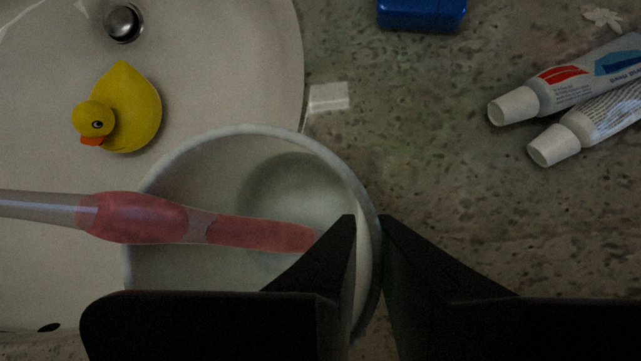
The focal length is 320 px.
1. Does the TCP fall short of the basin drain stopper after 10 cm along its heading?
yes
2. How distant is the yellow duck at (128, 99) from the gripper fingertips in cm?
30.1
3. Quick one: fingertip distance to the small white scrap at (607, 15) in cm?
20.8
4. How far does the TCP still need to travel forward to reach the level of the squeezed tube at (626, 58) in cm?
10.2
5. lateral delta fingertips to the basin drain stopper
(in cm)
left: 25.8
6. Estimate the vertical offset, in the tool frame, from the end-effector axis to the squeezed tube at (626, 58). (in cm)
up: 5.3
